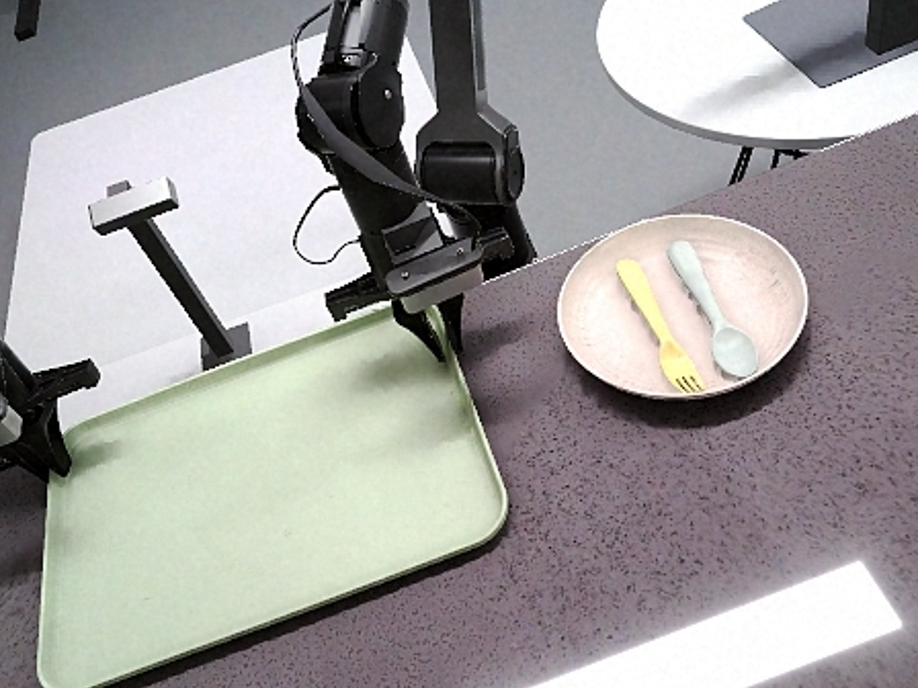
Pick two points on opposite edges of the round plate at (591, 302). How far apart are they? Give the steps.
Actual span ≈ 19.7 cm
Opposite edges: (557, 307), (807, 307)
Span in pixels = 807 − 557 = 250 px
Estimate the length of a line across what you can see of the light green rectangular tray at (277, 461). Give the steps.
Actual span ≈ 37.9 cm
Opposite edges: (43, 570), (475, 410)
Span in pixels = √((475 − 43)² + (570 − 410)²) = 461 px
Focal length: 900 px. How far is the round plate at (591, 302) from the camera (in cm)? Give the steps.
Distance from the camera = focal length × actual span ÷ span in pixels = 900 × 19.7 ÷ 250 = 70.9 cm
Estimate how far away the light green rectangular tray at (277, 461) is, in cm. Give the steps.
Distance from the camera = focal length × actual span ÷ span in pixels = 900 × 37.9 ÷ 461 = 74.0 cm
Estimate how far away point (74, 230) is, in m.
1.232
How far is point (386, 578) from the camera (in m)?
0.648
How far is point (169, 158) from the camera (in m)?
1.295
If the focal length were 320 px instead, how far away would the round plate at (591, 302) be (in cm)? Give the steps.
Distance from the camera = focal length × actual span ÷ span in pixels = 320 × 19.7 ÷ 250 = 25.2 cm
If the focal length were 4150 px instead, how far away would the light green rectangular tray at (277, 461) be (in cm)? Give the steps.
Distance from the camera = focal length × actual span ÷ span in pixels = 4150 × 37.9 ÷ 461 = 341.2 cm
